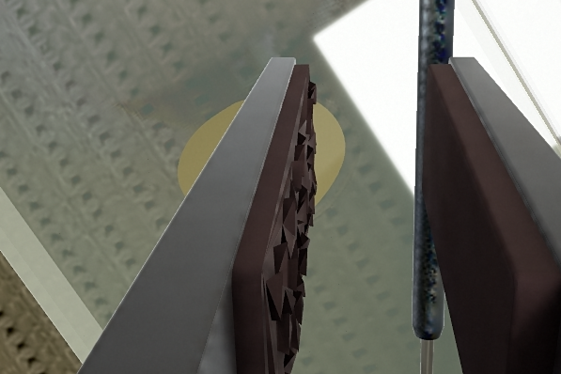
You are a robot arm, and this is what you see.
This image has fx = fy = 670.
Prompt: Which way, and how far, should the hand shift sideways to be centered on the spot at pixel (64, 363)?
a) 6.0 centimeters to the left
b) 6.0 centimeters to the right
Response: a) 6.0 centimeters to the left

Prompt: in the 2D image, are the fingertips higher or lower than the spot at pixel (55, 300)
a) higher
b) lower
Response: a) higher

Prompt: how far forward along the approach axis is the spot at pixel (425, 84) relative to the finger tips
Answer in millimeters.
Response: 18 millimeters

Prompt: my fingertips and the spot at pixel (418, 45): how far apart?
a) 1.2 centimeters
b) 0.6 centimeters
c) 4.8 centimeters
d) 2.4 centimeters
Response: d) 2.4 centimeters

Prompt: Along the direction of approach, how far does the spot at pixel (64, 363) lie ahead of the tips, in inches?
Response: 0.7 inches

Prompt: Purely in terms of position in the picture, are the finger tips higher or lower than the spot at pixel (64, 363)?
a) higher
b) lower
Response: a) higher

